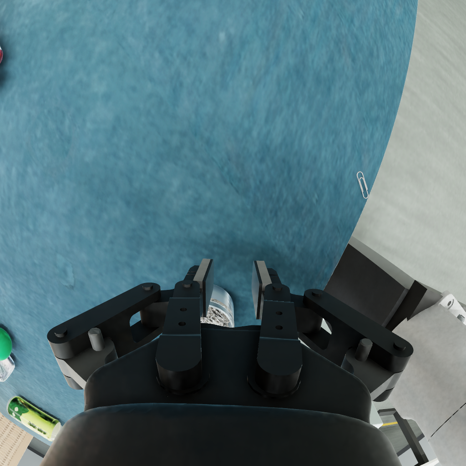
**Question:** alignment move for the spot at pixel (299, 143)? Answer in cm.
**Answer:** right: 5.9, up: 9.4

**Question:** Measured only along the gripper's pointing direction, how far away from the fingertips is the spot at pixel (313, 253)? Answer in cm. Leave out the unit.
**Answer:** 8.3

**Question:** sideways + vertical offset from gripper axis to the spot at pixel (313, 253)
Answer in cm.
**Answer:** right: 8.0, down: 1.2

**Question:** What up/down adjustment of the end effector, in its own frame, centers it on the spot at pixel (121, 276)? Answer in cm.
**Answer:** down: 3.9

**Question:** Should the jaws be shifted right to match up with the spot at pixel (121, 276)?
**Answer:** No

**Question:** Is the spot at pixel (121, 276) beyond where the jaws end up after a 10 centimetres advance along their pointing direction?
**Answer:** No

